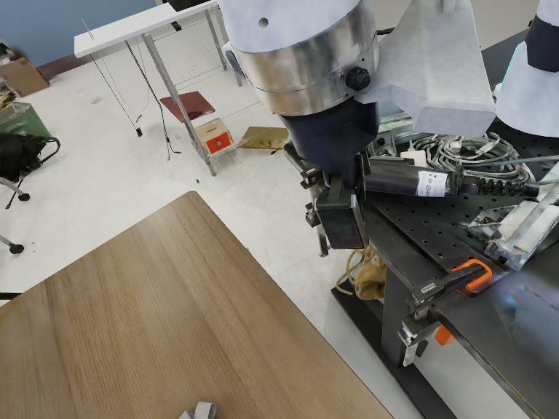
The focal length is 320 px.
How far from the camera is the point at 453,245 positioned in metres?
0.43

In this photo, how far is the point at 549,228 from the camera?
1.208ft

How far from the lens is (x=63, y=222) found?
1833mm

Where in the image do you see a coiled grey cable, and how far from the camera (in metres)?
[525,173], 0.464 metres

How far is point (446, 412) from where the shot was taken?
84.9cm

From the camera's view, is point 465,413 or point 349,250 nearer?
point 465,413

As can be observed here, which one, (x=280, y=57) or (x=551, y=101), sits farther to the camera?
(x=551, y=101)

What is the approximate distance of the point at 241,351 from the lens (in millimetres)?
407

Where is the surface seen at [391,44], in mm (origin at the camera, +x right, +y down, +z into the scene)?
(75, -111, 214)

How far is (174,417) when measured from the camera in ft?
1.22

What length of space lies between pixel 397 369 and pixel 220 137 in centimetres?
131.3

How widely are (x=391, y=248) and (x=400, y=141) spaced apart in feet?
0.74

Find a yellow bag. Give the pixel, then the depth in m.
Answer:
(368,283), 0.969 m

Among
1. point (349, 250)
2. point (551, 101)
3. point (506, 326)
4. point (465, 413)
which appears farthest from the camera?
point (349, 250)

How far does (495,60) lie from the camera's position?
73.3cm

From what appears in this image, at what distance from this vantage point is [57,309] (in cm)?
51.5

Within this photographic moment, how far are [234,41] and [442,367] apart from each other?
1.10m

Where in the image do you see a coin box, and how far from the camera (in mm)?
[215, 137], 1681 mm

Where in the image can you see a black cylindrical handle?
(429, 184)

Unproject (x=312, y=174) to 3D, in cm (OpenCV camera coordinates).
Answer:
(5.5, -5.9, 53.2)

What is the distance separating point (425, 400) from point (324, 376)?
0.70 m
